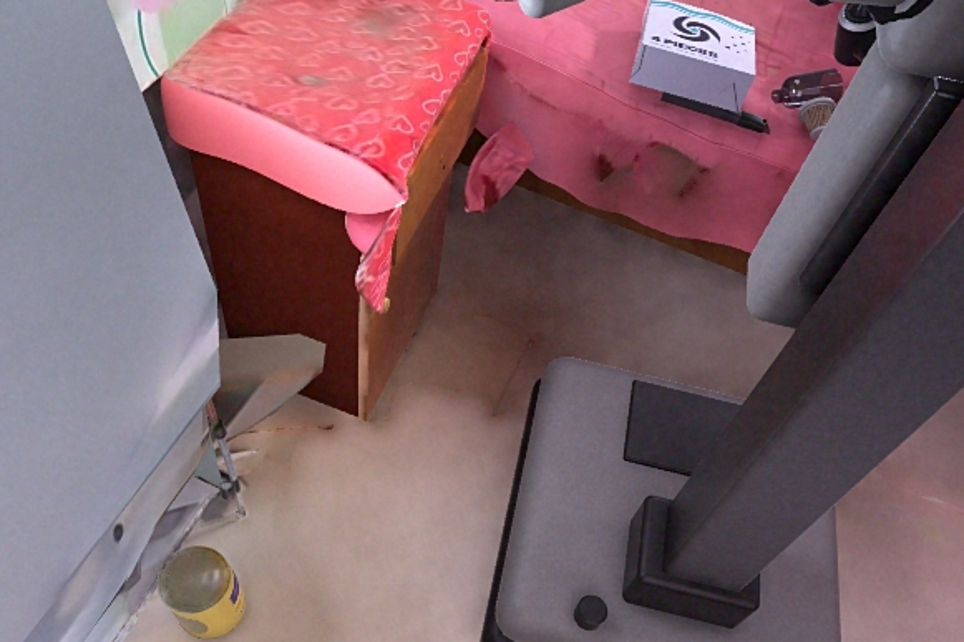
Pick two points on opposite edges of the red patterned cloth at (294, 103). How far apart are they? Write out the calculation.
Real span ~ 31.7 cm
Edge pixels: (180, 58), (417, 153)
Span in pixels = sqrt((417 - 180)**2 + (153 - 58)**2) = 255 px
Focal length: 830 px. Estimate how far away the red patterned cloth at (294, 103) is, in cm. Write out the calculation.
Depth = focal length * real span / span in pixels = 830 * 31.7 / 255 = 103.2 cm
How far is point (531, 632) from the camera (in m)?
1.101
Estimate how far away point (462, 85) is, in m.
1.119
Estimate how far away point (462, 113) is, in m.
1.152
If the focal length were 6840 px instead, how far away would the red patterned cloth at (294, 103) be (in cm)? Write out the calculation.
Depth = focal length * real span / span in pixels = 6840 * 31.7 / 255 = 850.3 cm
